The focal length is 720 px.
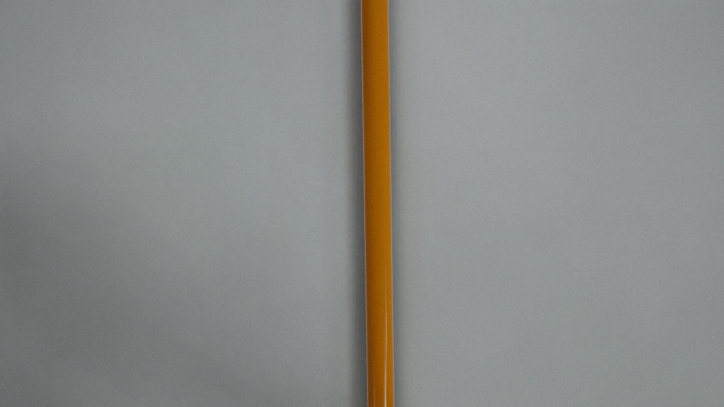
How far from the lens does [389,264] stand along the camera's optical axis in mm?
109

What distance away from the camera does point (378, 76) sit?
0.107 metres

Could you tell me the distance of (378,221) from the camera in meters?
0.108

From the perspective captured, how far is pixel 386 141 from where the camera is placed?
108mm

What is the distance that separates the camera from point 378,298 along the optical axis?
0.356ft

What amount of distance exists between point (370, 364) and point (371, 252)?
1.7 centimetres

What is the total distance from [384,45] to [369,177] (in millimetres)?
20

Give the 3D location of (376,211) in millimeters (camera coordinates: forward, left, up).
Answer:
(108, -2, -1)

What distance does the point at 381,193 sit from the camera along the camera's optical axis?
0.108m

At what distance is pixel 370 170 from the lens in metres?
0.108

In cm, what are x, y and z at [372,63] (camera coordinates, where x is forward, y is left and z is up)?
(10.7, -0.2, 2.1)

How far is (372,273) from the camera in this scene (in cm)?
10.9
